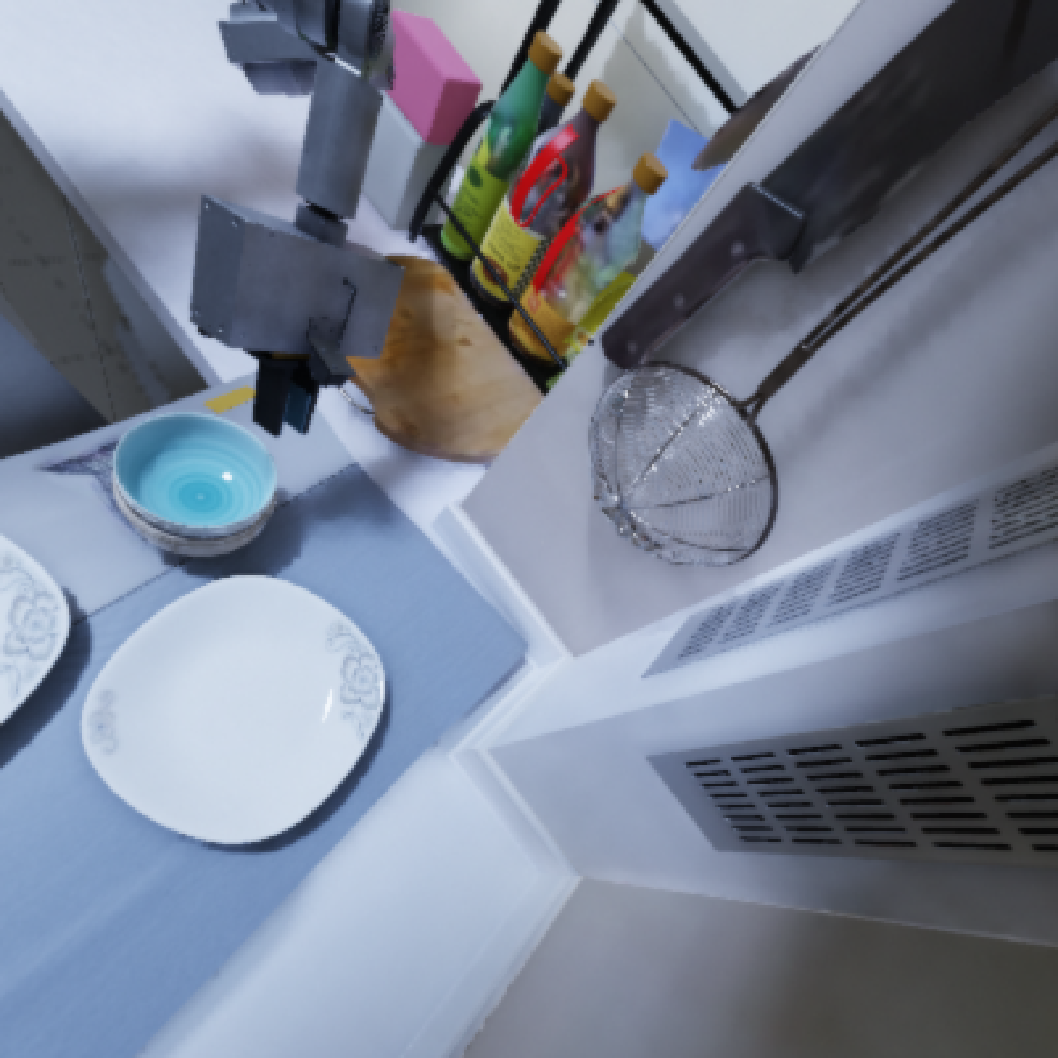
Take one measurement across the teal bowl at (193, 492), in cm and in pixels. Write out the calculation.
Real size ≈ 10.8 cm
Edge pixels: (189, 530), (201, 414)
Size in pixels = √((201 − 189)² + (530 − 414)²) = 117 px
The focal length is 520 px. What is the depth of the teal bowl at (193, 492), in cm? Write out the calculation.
Distance = focal length × real size / size in pixels = 520 × 10.8 / 117 = 48.0 cm
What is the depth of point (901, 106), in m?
0.229
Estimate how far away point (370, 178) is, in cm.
79.8
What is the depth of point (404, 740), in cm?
52.0
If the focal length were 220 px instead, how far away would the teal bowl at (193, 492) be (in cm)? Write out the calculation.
Distance = focal length × real size / size in pixels = 220 × 10.8 / 117 = 20.3 cm
